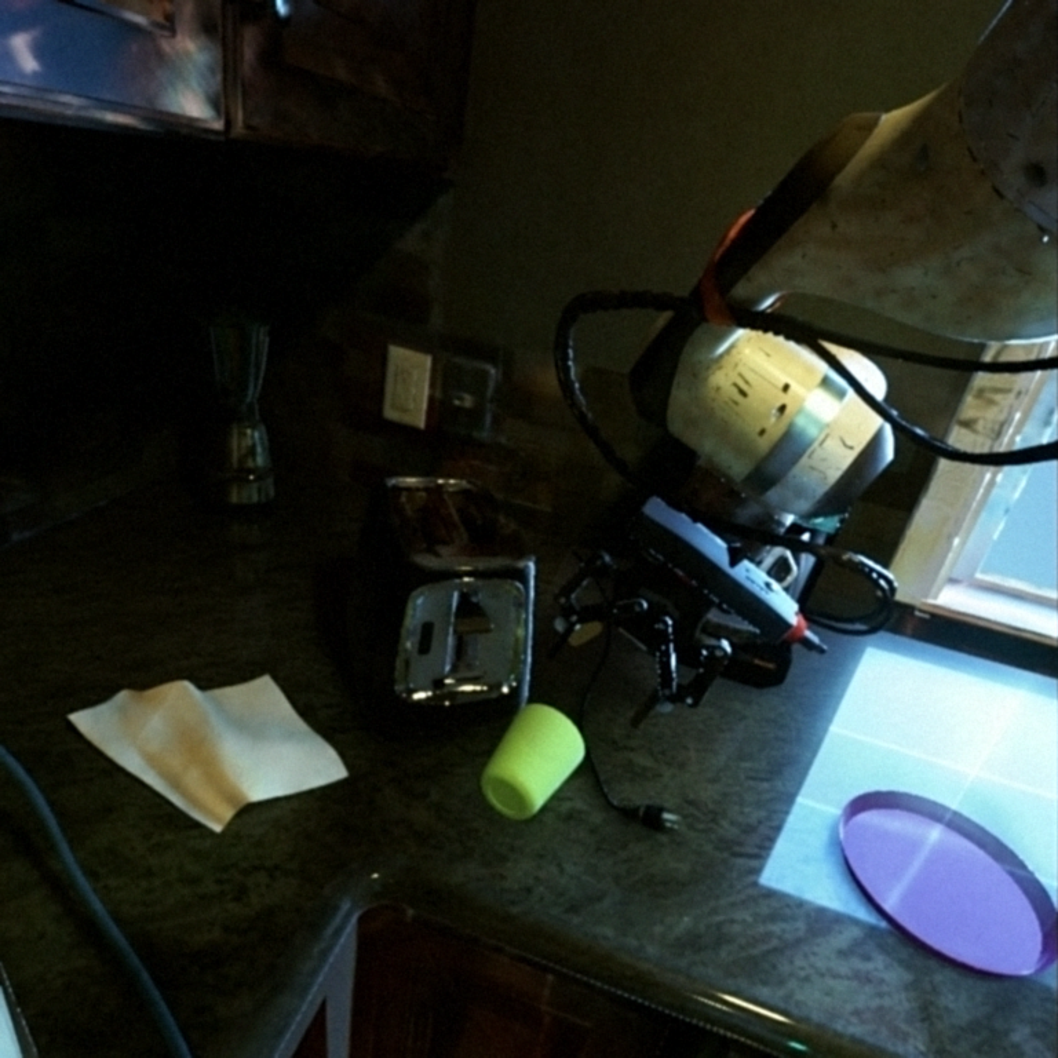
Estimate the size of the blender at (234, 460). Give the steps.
Real size: about 13.2 cm
Edges: (234, 427), (234, 513)
Apparent size = 513 - 427 = 86 px
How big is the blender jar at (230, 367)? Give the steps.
Real size: about 16.7 cm
Edges: (230, 305), (230, 426)
Apparent size = 426 - 305 = 121 px
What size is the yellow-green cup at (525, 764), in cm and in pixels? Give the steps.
Real size: about 10.2 cm
Edges: (491, 804), (566, 717)
Apparent size = sqrt((566 - 491)^2 + (804 - 717)^2) = 115 px
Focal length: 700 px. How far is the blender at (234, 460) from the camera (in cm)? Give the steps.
Depth = focal length * real size / apparent size = 700 * 13.2 / 86 = 107.4 cm
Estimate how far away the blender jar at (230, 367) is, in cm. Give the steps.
Depth = focal length * real size / apparent size = 700 * 16.7 / 121 = 96.6 cm
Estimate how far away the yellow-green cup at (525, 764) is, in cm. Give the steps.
Depth = focal length * real size / apparent size = 700 * 10.2 / 115 = 62.1 cm
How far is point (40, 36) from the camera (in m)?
0.367
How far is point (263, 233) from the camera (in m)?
1.080
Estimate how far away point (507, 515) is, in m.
0.763
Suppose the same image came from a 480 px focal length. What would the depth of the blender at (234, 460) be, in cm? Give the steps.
Depth = focal length * real size / apparent size = 480 * 13.2 / 86 = 73.7 cm
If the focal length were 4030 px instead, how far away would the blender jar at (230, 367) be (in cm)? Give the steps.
Depth = focal length * real size / apparent size = 4030 * 16.7 / 121 = 556.2 cm
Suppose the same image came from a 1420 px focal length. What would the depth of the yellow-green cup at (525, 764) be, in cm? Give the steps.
Depth = focal length * real size / apparent size = 1420 * 10.2 / 115 = 125.9 cm
